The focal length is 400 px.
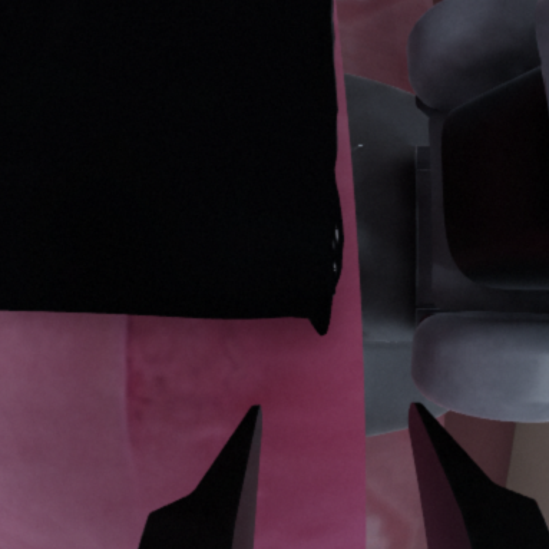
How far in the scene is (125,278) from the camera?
153 mm

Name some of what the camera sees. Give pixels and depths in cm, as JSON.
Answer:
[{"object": "black dress", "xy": [98, 82], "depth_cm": 15.0}]

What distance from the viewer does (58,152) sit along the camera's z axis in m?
0.14

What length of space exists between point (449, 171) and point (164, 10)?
6.92 inches

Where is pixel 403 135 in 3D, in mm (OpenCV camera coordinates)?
(183, -205, 541)

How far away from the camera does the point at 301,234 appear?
178 mm

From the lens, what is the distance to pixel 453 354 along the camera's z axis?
19.6 cm

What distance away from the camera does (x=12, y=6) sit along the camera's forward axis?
137 mm

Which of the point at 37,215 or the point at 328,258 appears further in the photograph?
the point at 328,258

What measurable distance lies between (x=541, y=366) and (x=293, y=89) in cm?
18.2

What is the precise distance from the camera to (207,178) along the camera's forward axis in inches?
6.50

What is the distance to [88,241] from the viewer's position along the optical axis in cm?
14.8

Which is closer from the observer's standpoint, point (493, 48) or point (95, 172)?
point (95, 172)

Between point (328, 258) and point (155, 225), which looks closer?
point (155, 225)

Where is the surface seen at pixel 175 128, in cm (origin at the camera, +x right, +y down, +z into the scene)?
(-4.3, -6.2, 16.1)

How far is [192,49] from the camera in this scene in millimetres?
164

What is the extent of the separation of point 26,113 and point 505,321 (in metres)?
0.25

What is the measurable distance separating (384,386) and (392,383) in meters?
0.01
